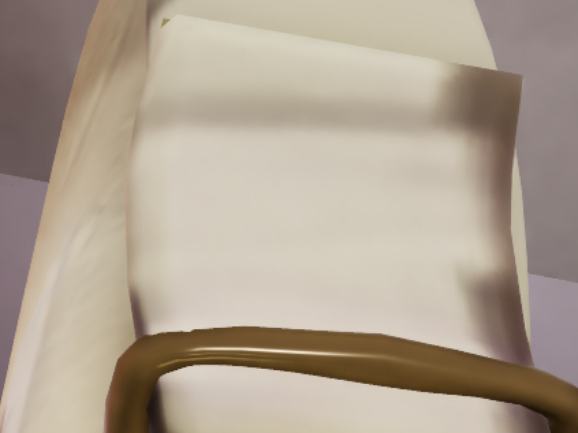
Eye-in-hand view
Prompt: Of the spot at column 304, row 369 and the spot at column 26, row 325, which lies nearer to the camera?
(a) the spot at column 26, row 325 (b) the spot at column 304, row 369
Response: b

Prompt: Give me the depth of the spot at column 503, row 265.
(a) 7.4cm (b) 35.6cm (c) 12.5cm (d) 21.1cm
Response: a

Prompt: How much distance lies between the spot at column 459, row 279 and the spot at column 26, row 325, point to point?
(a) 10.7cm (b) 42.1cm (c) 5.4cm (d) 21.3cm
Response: c

